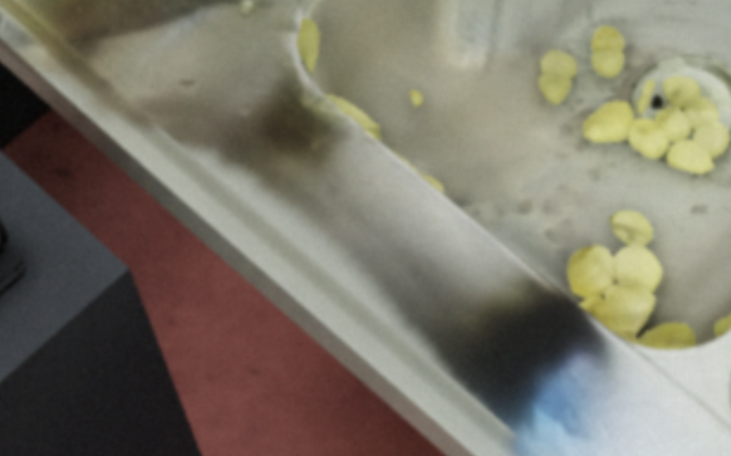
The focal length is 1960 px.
Query: Pixel (x=22, y=435) closer than pixel (x=618, y=60)? Write 1 for yes and 0 for no.
Result: 1
Query: Pixel (x=670, y=174): more than 200 centimetres from the lens or not? Write 1 for yes and 0 for no.
Result: 0
Query: Pixel (x=323, y=74) is less than 200 centimetres from camera, true? Write 1 for yes and 0 for no.
Result: 1
Query: how far away is pixel (x=630, y=93) from the camera in this shot
Use cm. No need to be exact. Write numbers in words.
Result: one hundred thirty centimetres
Query: Would you say pixel (x=34, y=58) lies more than 50 centimetres from where the camera is? Write 1 for yes and 0 for no.
Result: 1
Query: camera to pixel (x=418, y=404) distance pls
Use cm. No need to be exact. Write numbers in words.
Result: one hundred three centimetres
